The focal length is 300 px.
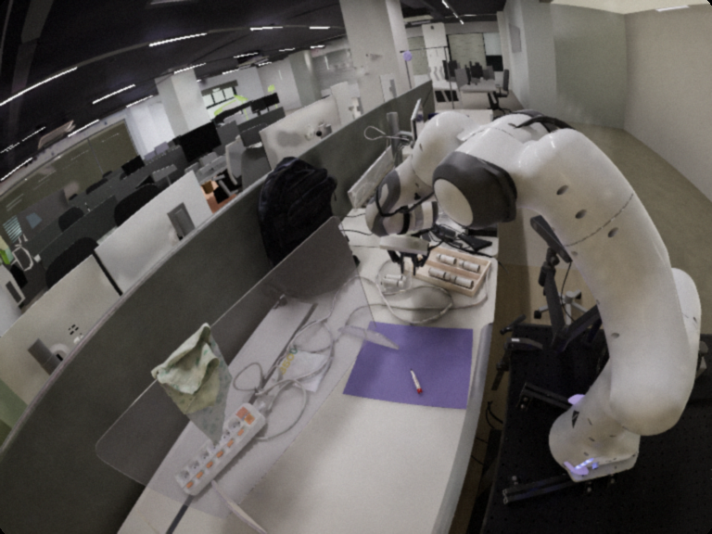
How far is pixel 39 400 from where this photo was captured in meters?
0.361

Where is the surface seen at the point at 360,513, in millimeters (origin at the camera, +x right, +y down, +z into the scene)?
(9, 521, 497)

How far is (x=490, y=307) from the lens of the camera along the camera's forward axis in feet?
2.894

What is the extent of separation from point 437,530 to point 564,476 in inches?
10.93

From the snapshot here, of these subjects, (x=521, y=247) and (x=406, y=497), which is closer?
(x=406, y=497)

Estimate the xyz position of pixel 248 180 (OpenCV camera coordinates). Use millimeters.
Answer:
(-917, -742, 2426)

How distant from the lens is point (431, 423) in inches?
25.22

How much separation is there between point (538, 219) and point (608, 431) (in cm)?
51.6

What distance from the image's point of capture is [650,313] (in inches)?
7.85

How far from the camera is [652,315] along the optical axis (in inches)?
7.79

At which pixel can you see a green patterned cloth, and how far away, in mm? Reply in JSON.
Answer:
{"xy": [190, 379], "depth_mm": 394}

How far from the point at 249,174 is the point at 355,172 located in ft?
3.865

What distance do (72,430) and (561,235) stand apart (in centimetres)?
101.5

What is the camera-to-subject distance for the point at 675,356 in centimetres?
17.1

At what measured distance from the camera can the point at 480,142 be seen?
322 mm

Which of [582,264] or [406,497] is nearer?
[582,264]

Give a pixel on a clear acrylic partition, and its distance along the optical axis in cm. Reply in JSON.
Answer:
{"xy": [271, 377], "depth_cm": 58.6}

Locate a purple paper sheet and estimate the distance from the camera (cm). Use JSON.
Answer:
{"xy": [436, 362], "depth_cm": 77.4}

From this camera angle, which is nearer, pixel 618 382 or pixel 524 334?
pixel 618 382

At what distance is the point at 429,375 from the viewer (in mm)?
747
